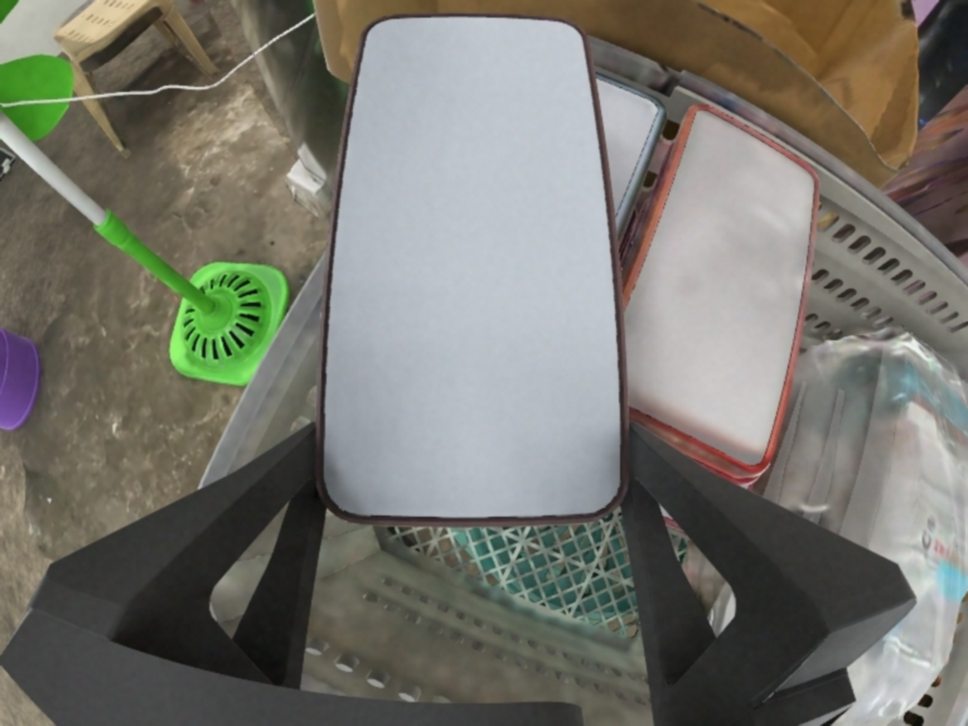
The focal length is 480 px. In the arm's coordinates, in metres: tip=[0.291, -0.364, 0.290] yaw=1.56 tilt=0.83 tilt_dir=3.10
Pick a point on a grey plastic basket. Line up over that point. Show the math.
Grey plastic basket: pixel (398, 624)
Spot straight below the gripper: (467, 476)
Gap right in the picture ≈ -0.037 m
Gap up in the picture ≈ -0.085 m
Picture right, in the arm's axes = (cos(yaw), sin(yaw)) = (cos(1.56), sin(1.56)) = (0.011, 1.000)
Picture up, in the arm's axes = (-sin(yaw), cos(yaw)) = (-1.000, 0.011)
Move = gap right · picture right + gap up · picture up = -0.037 · (0.011, 1.000) + (-0.085) · (-1.000, 0.011) = (0.085, -0.038) m
New position = tip + move = (0.291, -0.364) + (0.085, -0.038) = (0.376, -0.402) m
Distance to move = √(0.085² + (-0.038)²) = 0.093 m
Lined up to begin with (within 0.02 m)? 0.093 ≥ 0.02, so no
